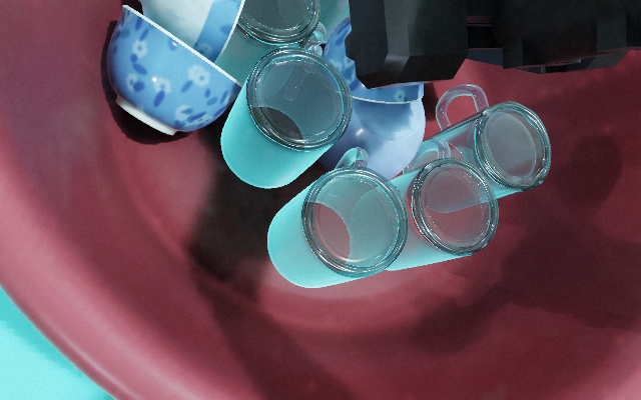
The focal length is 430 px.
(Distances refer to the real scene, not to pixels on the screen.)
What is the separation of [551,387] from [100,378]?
0.629 ft

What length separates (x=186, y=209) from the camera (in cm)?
28.6

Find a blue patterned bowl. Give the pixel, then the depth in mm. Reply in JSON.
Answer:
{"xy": [179, 81], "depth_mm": 230}

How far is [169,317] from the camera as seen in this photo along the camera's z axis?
0.534ft

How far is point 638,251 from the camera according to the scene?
0.256 m

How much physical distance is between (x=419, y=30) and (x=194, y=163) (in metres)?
0.184

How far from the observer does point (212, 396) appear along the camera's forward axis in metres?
0.134

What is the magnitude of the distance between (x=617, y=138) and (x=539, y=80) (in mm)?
80

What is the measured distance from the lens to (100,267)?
147 millimetres

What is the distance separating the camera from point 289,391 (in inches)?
6.58

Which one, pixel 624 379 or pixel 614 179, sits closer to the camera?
pixel 624 379

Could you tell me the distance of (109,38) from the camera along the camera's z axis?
261 millimetres

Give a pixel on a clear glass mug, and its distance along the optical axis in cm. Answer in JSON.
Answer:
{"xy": [350, 235], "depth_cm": 22.7}

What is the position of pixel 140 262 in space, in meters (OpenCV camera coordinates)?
(-0.079, 0.028, 0.189)

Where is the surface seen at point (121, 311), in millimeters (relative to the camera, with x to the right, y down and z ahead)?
(-62, 35, 135)

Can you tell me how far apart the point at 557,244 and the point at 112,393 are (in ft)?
0.934

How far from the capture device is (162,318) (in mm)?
157

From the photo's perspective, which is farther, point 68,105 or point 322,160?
point 322,160

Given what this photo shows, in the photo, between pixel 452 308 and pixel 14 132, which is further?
pixel 452 308
